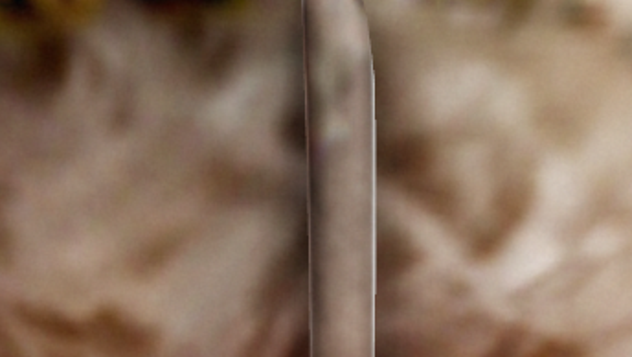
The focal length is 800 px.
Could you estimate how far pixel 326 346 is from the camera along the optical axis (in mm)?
104

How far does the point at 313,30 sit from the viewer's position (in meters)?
0.094

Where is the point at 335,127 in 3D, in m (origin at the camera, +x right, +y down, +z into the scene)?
(0.002, -0.006, 0.096)

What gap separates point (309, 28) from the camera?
0.311 ft

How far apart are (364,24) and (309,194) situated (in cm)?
2.2

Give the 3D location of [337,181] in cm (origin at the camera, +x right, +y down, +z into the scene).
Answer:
(0.3, 0.0, 9.8)

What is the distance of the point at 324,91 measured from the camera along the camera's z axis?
95mm

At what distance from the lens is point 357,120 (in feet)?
0.317

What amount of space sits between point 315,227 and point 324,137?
0.039 ft

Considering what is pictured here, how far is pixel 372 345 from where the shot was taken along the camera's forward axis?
0.107 meters

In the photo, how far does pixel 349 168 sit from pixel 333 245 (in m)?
0.010

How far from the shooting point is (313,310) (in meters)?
0.105

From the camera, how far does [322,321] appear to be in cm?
10.4

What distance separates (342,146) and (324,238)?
0.040ft

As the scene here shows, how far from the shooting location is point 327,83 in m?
0.095

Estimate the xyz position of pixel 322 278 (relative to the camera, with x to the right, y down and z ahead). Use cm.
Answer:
(0.1, 1.3, 10.2)
